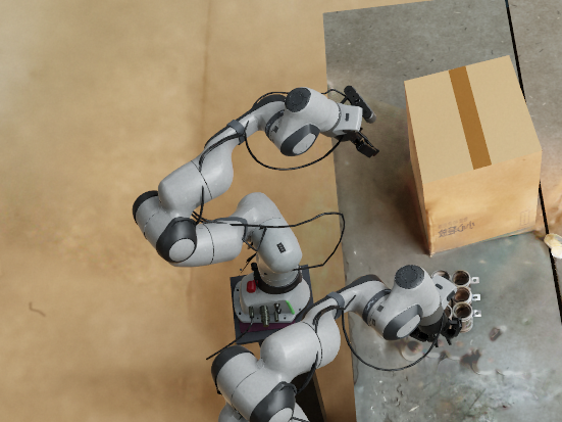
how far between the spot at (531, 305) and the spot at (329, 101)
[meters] The actual distance between the spot at (531, 305) and the spot at (329, 101) is close to 0.88m.
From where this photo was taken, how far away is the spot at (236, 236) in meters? The camera sees the spot at (236, 236) at a depth of 3.09m.
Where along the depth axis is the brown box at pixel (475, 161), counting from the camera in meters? The picture puts the brown box at pixel (475, 161) at a depth of 3.20m.
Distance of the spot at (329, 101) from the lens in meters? The z-distance from the camera to the spot at (329, 101) is 3.01m.
